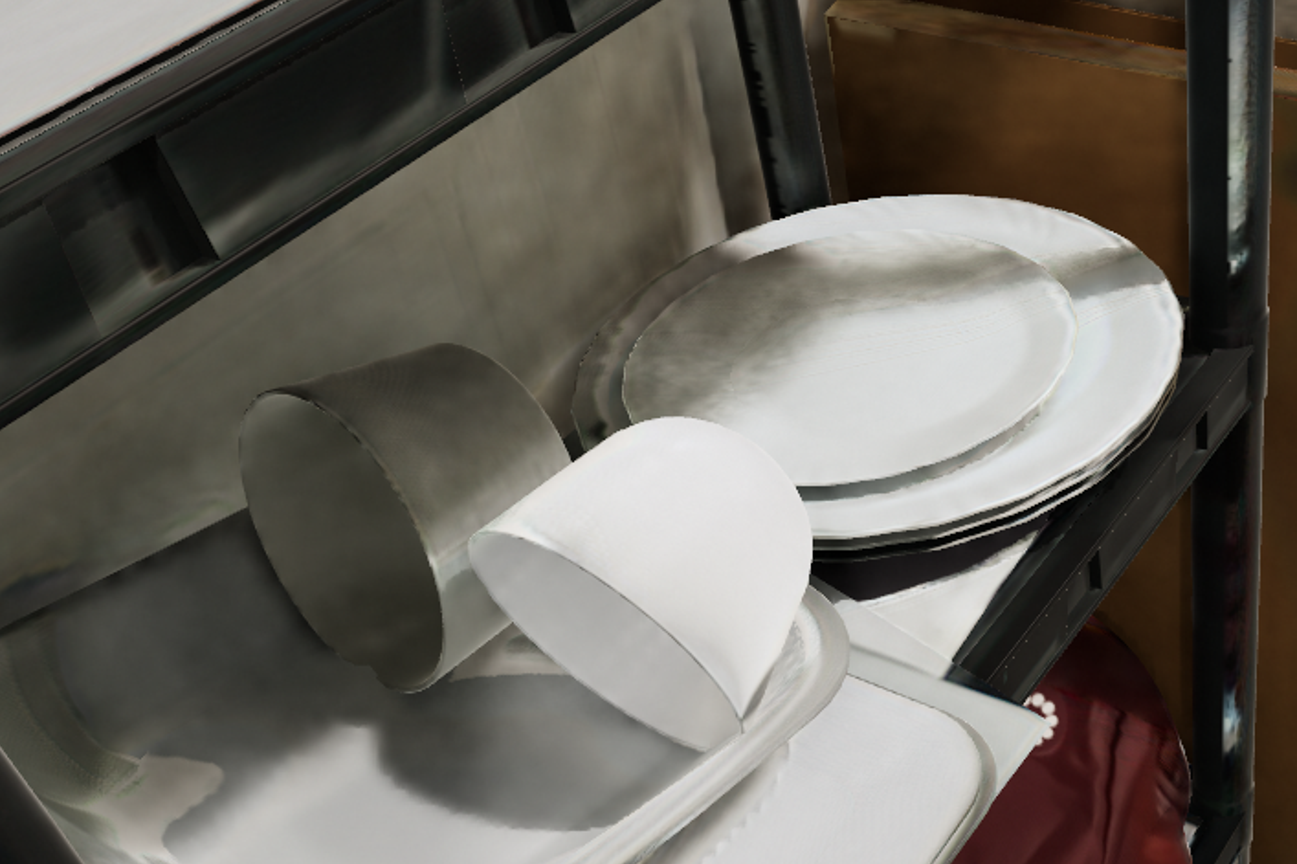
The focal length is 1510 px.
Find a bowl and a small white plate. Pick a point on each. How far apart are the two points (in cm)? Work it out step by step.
Bowl: at (415, 432), depth ≈ 51.0 cm
Small white plate: at (850, 314), depth ≈ 72.6 cm
Gap in the image plane ≈ 18.4 cm
Depth gap = 72.6 - 51.0 = 21.6 cm
Total distance = √(gap in the image plane² + depth gap²) = √(18.4² + 21.6²) = 28.4 cm
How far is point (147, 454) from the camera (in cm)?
59.9
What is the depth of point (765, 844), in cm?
51.1
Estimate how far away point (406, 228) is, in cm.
66.8
